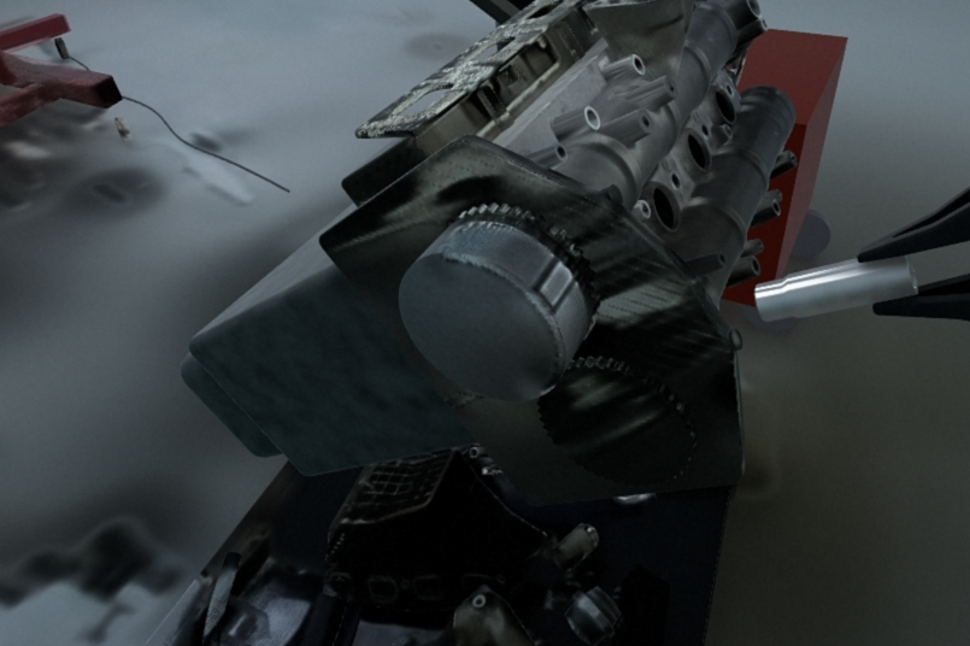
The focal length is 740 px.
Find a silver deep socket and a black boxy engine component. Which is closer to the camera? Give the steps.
Silver deep socket: pixel (879, 275), depth ≈ 30.5 cm
Black boxy engine component: pixel (431, 522), depth ≈ 100.7 cm
Depths: 30.5 < 100.7
Closer: silver deep socket
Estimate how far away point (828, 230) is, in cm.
171.5
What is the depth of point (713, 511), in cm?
110.1
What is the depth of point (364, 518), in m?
1.025
